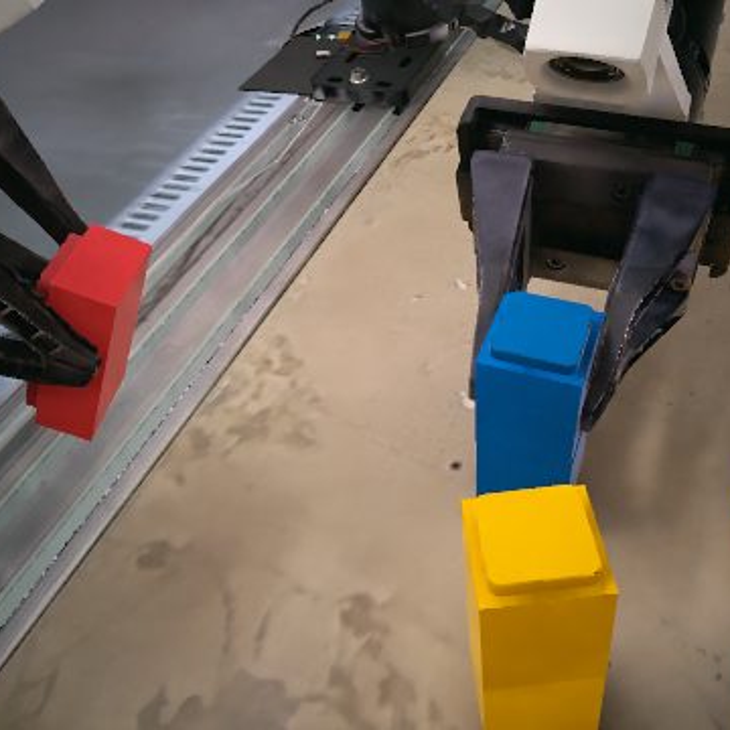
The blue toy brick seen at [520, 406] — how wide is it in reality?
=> ~3.3 cm
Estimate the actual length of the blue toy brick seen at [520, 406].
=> ~5.2 cm
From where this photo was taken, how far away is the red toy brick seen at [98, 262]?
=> ~25.1 cm
